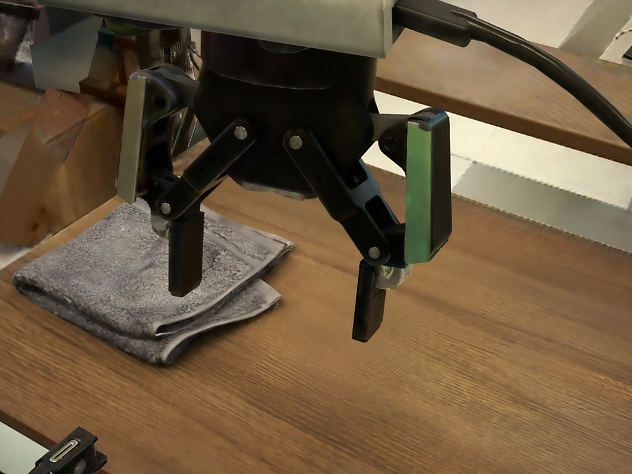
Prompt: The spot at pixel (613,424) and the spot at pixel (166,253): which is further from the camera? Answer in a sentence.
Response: My answer is the spot at pixel (166,253).

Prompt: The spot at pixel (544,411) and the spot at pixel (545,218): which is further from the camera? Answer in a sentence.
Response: My answer is the spot at pixel (545,218).

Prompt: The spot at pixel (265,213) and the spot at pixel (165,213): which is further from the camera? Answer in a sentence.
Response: My answer is the spot at pixel (265,213).

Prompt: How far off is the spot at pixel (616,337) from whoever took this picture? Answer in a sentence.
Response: I'd say 836 mm.

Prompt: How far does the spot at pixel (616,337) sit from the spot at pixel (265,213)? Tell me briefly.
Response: Just about 339 mm.

